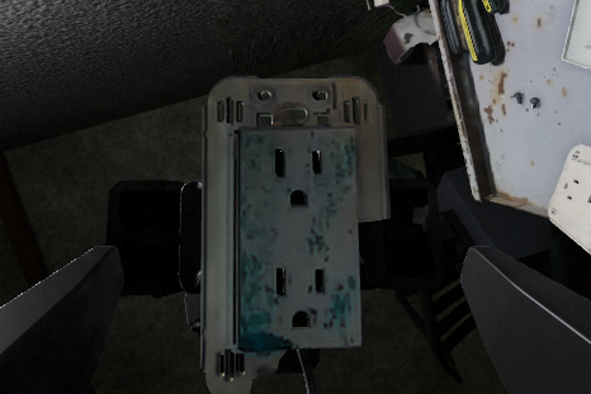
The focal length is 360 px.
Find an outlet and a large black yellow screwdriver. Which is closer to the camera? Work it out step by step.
Outlet: pixel (313, 199), depth ≈ 12.0 cm
Large black yellow screwdriver: pixel (468, 9), depth ≈ 34.5 cm
Comparison: 12.0 < 34.5
Closer to the camera: outlet
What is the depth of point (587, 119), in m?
0.279
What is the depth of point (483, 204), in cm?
48.5
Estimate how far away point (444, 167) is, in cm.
100.3
